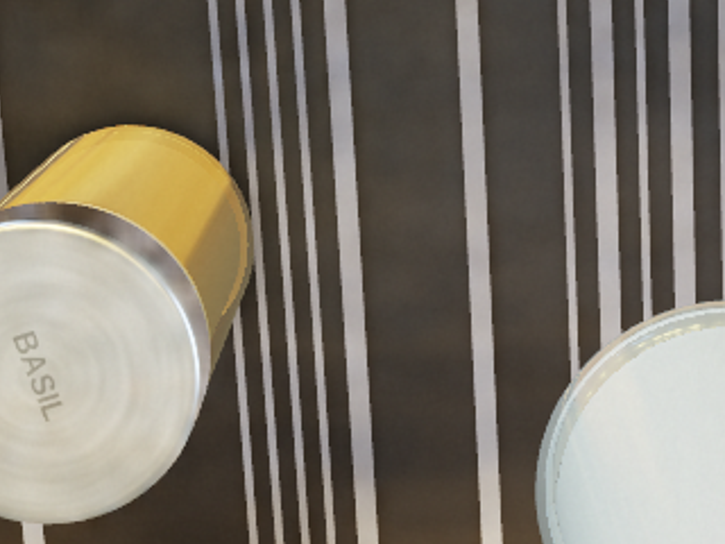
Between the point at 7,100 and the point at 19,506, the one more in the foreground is the point at 19,506.
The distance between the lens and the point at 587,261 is 353 mm.
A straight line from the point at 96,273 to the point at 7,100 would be 97 mm long.
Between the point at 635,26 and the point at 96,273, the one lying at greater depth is the point at 635,26.
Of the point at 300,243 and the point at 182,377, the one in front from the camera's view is the point at 182,377.
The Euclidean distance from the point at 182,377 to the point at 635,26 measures 123 mm.
